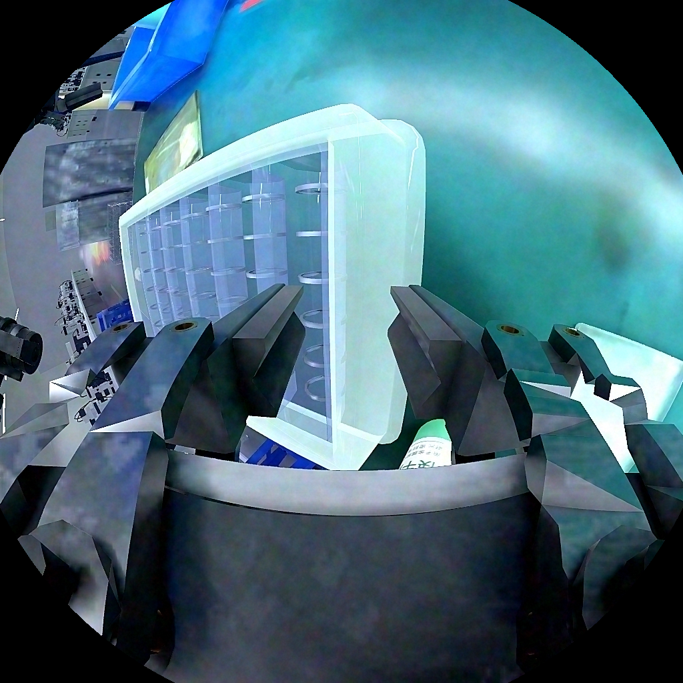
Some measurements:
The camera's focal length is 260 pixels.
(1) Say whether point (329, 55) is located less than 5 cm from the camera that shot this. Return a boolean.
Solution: false
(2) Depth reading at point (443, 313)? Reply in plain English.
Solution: Estimated at 6.7 cm.
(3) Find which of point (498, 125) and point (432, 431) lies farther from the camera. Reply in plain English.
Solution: That would be point (432, 431).
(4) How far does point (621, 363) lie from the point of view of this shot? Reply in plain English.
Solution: The depth is 7.9 cm.
